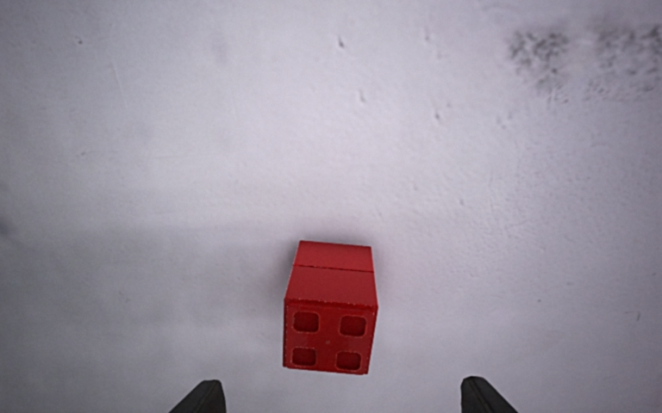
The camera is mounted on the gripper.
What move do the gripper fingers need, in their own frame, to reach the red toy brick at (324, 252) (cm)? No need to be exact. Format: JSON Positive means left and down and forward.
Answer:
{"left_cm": 1, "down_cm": -1, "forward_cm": 6}
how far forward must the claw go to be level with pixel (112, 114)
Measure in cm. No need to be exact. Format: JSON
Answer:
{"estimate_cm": 7}
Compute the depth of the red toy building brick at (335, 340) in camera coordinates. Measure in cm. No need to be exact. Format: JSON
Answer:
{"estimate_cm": 12}
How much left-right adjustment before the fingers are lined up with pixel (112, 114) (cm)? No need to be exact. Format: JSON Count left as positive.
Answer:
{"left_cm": 9}
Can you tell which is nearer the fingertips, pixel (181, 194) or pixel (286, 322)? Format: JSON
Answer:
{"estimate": "pixel (286, 322)"}
